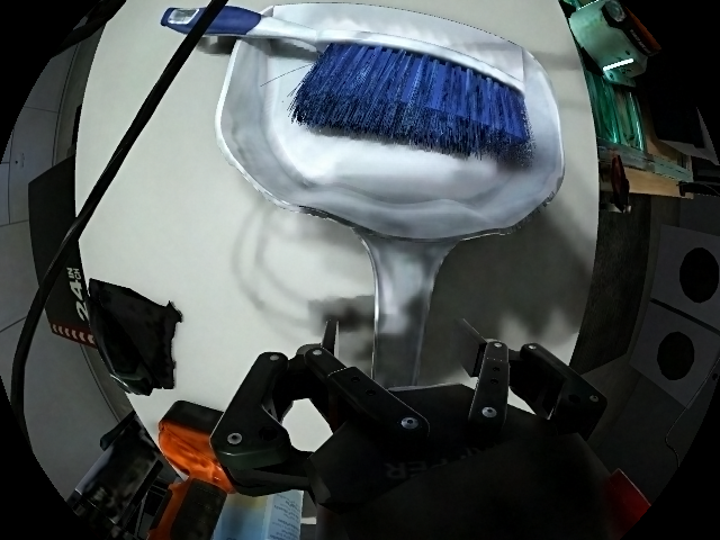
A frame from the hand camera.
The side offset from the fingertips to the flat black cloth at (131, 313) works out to 25.9 centimeters to the left.
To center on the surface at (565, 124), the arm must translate right.
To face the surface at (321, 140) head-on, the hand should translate 5.0 centimeters to the left and 12.9 centimeters up.
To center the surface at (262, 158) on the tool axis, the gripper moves 8.6 centimeters to the left and 11.2 centimeters up.
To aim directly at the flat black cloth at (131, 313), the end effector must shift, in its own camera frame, down.
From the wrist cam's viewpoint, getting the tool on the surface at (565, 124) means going up.
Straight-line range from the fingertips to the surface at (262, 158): 14.2 centimeters.
